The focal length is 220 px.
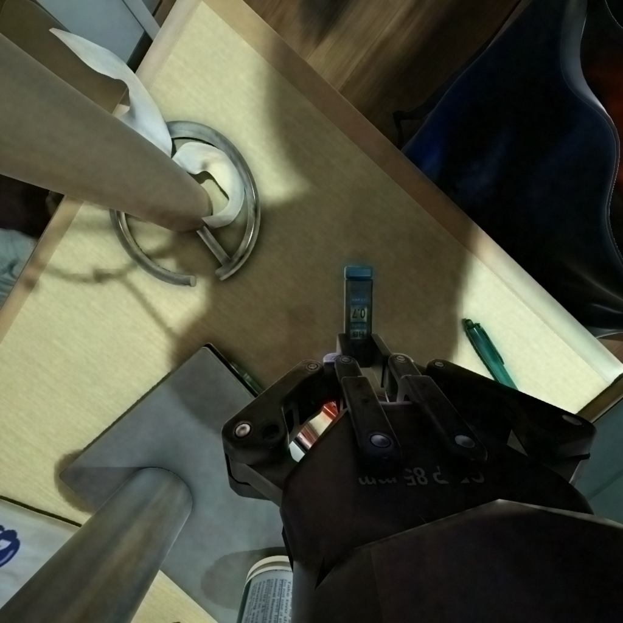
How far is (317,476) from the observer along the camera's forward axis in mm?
65

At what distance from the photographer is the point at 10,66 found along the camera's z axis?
2.64 inches

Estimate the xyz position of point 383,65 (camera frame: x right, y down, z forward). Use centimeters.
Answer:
(25.8, -88.2, 80.6)

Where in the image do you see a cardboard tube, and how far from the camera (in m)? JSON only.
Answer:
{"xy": [158, 190], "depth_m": 0.132}

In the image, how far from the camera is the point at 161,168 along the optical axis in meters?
0.130

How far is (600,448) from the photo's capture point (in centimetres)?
20.8

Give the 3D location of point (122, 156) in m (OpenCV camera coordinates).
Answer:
(-0.089, -0.073, 0.105)

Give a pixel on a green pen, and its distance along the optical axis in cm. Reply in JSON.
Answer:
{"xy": [479, 337], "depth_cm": 20.0}

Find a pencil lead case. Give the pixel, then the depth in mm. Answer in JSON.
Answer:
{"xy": [353, 310], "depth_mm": 159}

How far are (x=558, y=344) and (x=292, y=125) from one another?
30.5 centimetres

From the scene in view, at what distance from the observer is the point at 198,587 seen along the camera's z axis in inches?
9.94

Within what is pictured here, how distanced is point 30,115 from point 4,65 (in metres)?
0.011

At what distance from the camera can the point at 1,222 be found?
438 mm

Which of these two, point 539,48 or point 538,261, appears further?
point 538,261

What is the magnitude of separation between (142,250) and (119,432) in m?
0.181

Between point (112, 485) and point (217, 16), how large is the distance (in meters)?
0.440

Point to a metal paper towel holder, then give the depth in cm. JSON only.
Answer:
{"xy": [241, 254], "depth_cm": 19.8}

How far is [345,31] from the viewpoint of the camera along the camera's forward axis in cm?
79.4

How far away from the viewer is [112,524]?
17.5cm

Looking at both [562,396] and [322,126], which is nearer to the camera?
[322,126]

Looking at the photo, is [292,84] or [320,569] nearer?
[320,569]
